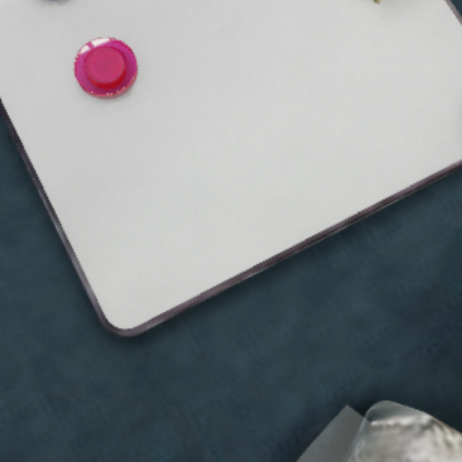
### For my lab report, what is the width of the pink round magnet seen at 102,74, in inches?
1.2 in

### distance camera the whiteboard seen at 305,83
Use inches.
8.3 in

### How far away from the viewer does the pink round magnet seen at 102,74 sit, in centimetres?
20.4 cm

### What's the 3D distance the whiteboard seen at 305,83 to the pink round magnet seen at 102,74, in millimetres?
97 mm

